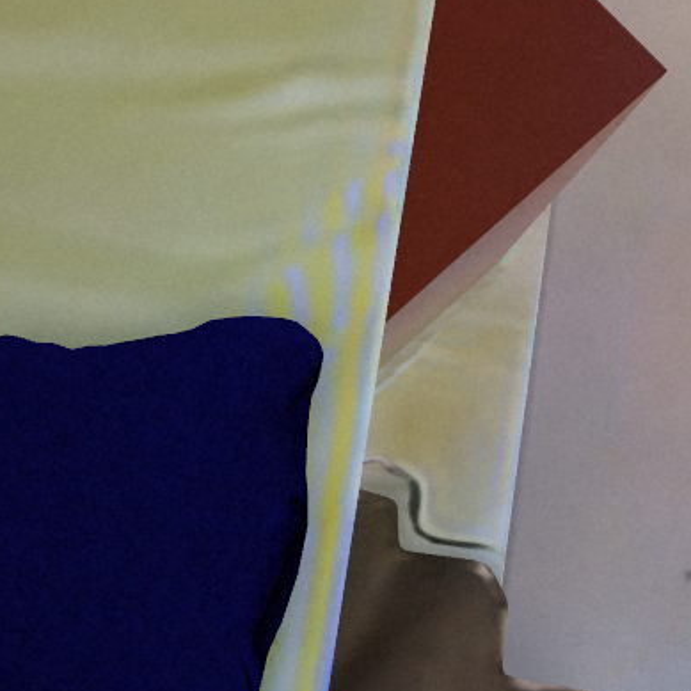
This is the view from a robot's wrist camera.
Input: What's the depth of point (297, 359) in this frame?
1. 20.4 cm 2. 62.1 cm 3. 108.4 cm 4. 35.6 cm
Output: 1
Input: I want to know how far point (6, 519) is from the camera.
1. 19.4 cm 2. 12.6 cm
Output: 1
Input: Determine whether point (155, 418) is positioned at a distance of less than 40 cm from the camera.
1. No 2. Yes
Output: 2
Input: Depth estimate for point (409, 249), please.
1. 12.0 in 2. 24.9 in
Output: 1
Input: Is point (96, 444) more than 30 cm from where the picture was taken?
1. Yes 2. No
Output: 2
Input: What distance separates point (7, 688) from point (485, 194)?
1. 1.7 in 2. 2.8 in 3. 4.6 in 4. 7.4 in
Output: 4
